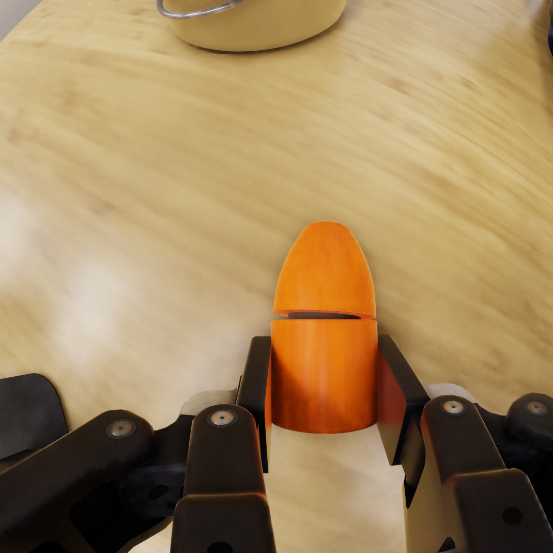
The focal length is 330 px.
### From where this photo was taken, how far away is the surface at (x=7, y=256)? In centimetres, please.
roughly 13.6cm

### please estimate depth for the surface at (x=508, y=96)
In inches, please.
roughly 5.4in

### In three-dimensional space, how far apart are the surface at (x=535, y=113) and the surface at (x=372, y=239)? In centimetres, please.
roughly 14.4cm

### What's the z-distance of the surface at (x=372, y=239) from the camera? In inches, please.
roughly 5.0in

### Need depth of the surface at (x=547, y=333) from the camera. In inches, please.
roughly 4.5in

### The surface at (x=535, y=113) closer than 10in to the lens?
yes

